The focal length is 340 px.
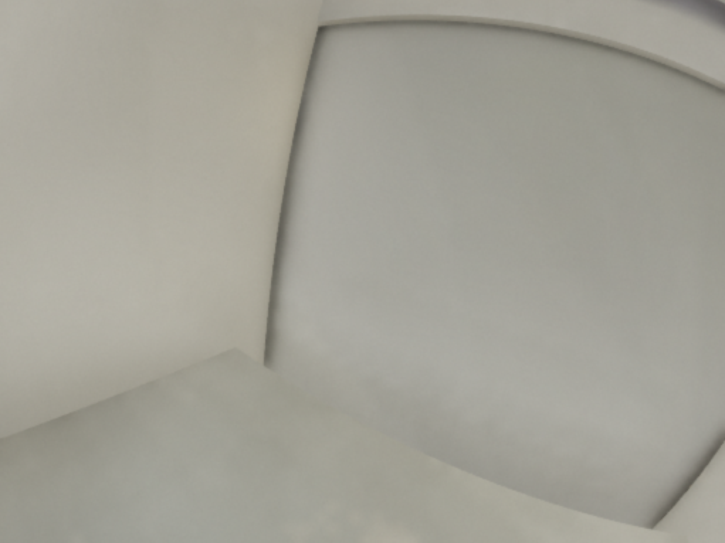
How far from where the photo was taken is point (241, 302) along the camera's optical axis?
27.8 cm

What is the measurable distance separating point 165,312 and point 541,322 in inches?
10.19

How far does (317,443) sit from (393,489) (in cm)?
5.9

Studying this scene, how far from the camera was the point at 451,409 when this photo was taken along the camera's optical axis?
243mm

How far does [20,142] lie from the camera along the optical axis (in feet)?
0.307

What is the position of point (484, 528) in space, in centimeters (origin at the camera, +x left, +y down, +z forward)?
(-7.1, 14.9, 14.7)

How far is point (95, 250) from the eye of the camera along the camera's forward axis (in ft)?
0.498

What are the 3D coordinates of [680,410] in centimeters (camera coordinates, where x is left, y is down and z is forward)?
(-22.9, 10.0, 15.0)

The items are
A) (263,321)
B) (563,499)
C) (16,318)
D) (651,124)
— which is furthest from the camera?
(263,321)

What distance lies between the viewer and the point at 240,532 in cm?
12.4

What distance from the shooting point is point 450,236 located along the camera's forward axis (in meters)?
0.224

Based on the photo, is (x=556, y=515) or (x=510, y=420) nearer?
(x=556, y=515)

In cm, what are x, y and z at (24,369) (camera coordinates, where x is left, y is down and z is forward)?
(19.6, 5.7, 11.9)

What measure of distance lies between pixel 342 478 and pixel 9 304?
0.708ft

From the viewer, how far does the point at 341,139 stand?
0.828 feet

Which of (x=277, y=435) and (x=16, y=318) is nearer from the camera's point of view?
(x=16, y=318)

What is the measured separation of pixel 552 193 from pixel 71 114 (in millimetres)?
280

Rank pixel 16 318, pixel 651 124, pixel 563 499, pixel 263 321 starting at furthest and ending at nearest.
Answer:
pixel 263 321 > pixel 563 499 > pixel 651 124 > pixel 16 318

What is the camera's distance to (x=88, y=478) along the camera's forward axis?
0.115m

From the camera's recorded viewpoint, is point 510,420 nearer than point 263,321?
Yes

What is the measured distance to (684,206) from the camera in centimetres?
13.9

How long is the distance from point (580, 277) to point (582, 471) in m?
0.159

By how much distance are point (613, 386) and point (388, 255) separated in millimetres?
193
